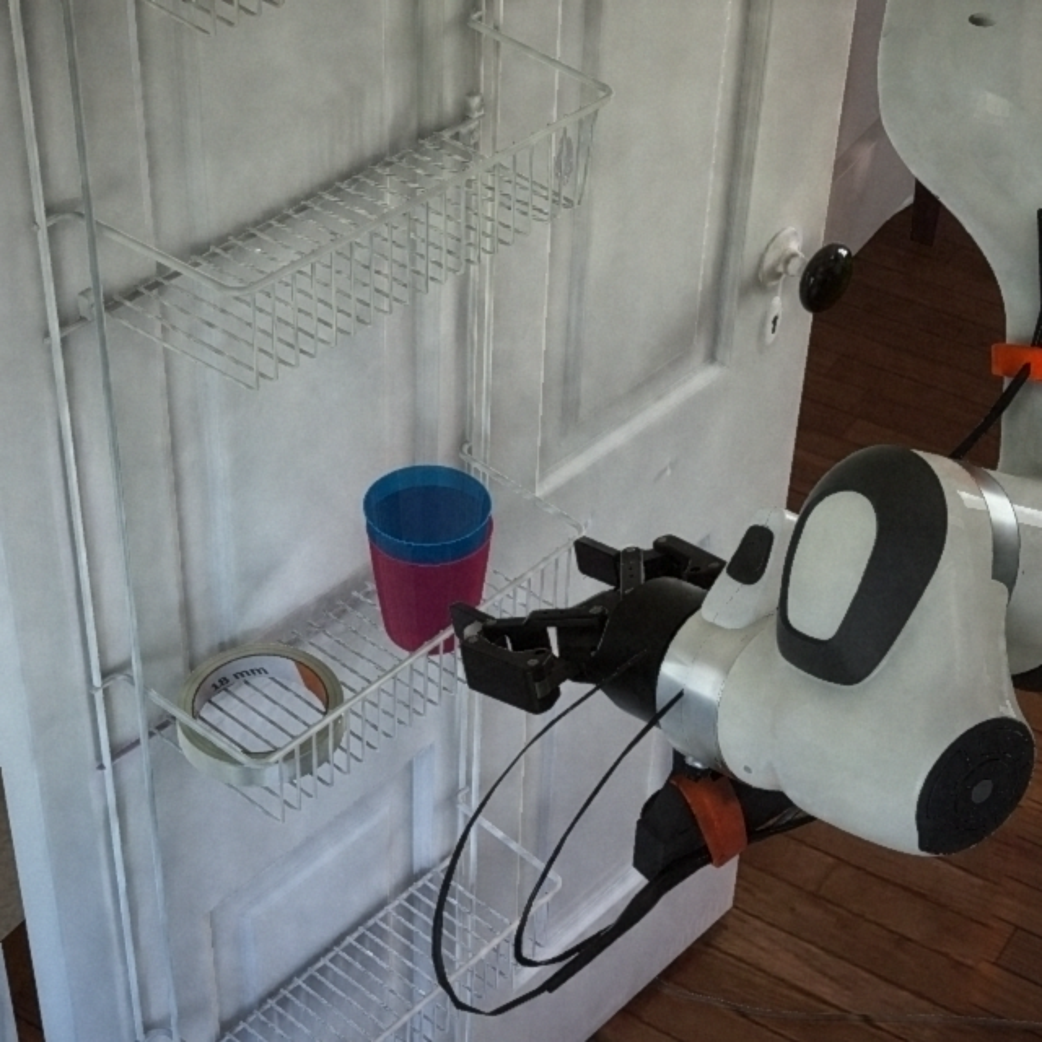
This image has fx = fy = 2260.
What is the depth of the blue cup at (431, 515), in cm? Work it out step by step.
True size ≈ 7.6 cm
Opposite edges: (364, 515), (490, 515)
Size in the image = 490 - 364 = 126 px
Depth = focal length * true size / size in the image = 2260 * 7.6 / 126 = 136.3 cm
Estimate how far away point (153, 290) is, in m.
1.18
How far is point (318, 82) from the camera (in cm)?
120.8
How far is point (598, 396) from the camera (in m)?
1.58
